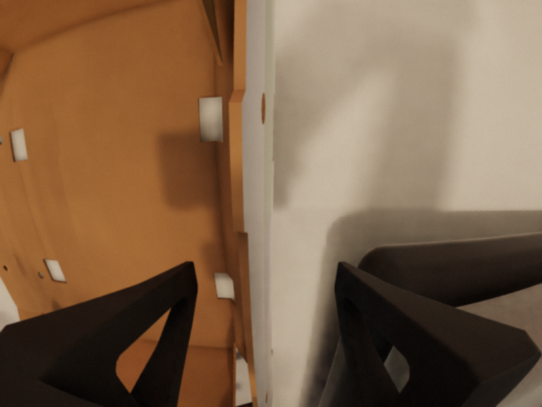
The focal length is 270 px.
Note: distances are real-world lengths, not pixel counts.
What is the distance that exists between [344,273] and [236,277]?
175mm

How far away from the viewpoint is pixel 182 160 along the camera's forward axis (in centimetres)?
22.6

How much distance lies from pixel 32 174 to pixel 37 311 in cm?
26.5

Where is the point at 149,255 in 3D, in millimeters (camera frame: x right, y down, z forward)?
(-129, 55, 263)

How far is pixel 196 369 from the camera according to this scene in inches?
11.75

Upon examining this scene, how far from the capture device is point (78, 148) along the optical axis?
0.710 feet

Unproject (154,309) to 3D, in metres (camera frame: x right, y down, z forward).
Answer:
(-0.032, 0.029, 0.065)

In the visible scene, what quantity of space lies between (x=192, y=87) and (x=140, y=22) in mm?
81

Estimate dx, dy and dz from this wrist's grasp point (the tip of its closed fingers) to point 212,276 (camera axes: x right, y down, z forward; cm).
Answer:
(-6.0, 4.9, 17.0)

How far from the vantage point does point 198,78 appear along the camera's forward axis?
0.198 meters

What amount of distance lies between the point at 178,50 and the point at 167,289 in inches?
7.69

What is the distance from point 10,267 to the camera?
0.906ft

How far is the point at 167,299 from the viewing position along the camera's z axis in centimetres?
7.4

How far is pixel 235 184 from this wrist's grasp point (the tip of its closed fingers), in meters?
0.054

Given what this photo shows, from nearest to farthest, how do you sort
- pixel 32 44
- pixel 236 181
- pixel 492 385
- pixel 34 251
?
1. pixel 492 385
2. pixel 236 181
3. pixel 32 44
4. pixel 34 251

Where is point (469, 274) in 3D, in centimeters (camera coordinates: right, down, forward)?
(14.7, 5.3, 15.7)

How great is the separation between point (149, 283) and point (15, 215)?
349 millimetres

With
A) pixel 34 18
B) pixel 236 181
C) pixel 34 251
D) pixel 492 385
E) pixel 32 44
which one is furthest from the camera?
pixel 34 251

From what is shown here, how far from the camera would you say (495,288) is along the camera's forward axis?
0.154 m

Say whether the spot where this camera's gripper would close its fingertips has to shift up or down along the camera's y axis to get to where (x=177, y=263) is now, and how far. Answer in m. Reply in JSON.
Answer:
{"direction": "down", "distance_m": 0.035}

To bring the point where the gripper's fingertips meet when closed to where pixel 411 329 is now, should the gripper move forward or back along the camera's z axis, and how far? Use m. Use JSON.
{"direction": "back", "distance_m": 0.059}

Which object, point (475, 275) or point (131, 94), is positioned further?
point (131, 94)

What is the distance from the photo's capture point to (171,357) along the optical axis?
2.98 inches

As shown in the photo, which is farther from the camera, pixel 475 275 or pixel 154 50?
pixel 154 50

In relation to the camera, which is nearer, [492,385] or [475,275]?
[492,385]

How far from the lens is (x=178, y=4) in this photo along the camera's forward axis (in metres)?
0.172
